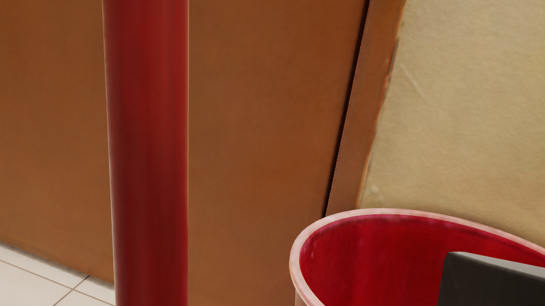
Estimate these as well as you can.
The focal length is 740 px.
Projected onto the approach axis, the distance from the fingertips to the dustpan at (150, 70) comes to 2 inches.
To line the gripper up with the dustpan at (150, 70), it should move 0 inches left and 1 inch up.
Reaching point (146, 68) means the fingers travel 0 inches left, 1 inch up and 2 inches forward.
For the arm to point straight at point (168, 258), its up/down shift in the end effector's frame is 1 inch down.
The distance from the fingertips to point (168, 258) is 2 inches.
